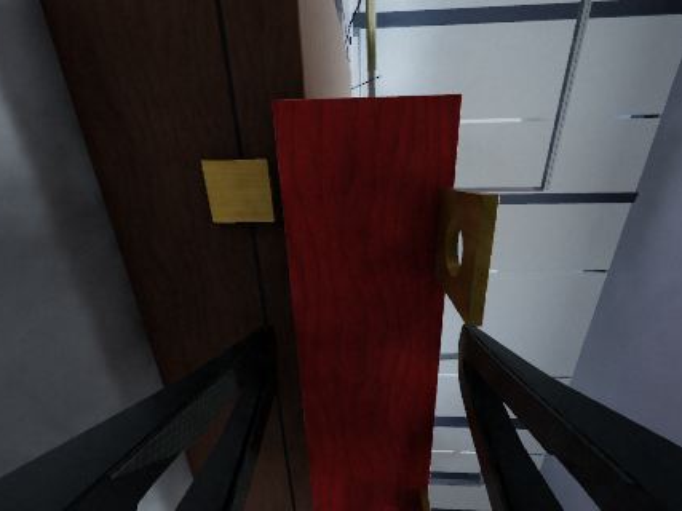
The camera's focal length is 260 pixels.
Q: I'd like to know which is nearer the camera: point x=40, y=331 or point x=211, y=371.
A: Point x=211, y=371.
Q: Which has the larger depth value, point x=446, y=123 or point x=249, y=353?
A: Point x=249, y=353.
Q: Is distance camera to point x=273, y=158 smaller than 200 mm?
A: Yes.
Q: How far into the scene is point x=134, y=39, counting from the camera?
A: 97 mm.
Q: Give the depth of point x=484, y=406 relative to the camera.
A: 77 mm.
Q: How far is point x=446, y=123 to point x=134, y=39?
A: 112 mm.
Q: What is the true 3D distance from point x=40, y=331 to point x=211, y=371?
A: 76 mm.
